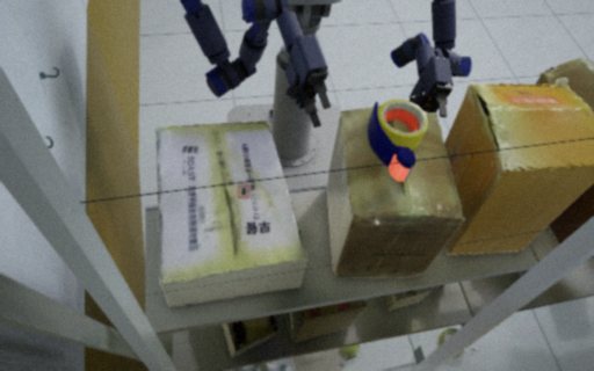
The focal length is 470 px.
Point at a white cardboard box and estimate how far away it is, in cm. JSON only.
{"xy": [248, 218], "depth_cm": 94.6}
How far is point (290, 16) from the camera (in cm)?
105.2
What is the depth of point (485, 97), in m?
0.888
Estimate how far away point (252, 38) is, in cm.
120.5
